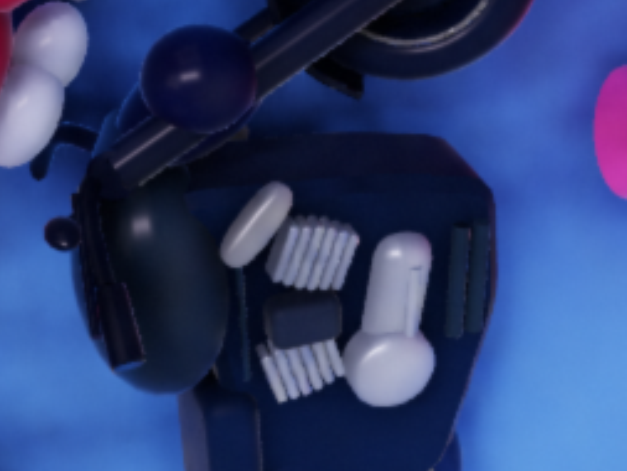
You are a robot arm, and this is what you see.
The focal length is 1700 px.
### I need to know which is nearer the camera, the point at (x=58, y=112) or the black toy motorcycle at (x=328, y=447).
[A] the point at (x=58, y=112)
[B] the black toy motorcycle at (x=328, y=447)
A

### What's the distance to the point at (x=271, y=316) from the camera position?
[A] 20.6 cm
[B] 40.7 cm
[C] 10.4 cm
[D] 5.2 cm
B

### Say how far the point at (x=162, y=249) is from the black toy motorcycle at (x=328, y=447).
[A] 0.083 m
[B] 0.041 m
A

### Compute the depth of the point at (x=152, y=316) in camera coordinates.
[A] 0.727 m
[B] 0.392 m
B

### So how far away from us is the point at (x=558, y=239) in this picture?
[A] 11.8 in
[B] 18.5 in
B

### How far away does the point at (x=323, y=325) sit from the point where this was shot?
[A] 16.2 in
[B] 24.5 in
A

